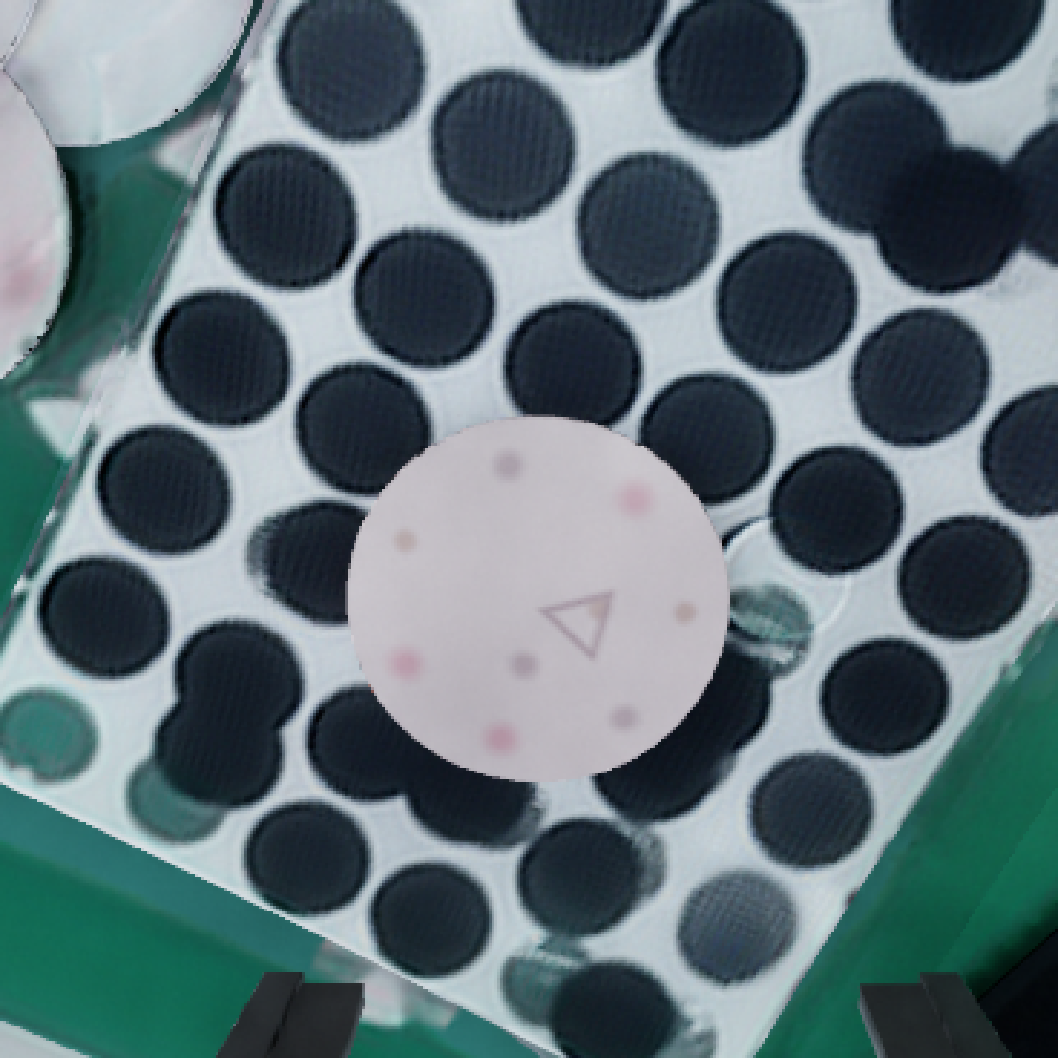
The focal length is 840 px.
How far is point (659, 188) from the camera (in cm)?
10.2
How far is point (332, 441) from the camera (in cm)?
10.9
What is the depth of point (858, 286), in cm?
10.4
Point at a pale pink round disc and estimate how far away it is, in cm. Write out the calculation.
Location: (570, 605)
Endpoints: (348, 598), (729, 598)
Apparent size = 729 − 348 = 381 px
Physical size ≈ 5.0 cm
Depth = focal length × physical size / apparent size = 840 × 5.0 / 381 = 11.0 cm
